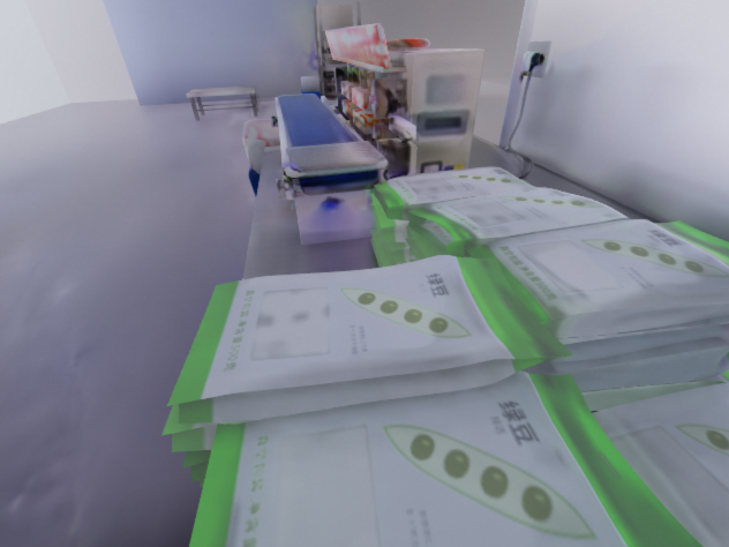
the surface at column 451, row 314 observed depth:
280 mm.
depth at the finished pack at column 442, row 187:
518 mm.
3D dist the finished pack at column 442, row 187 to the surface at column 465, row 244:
169 mm.
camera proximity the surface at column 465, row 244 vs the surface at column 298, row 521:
The surface at column 298, row 521.
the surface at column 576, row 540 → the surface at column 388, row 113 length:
677 mm.
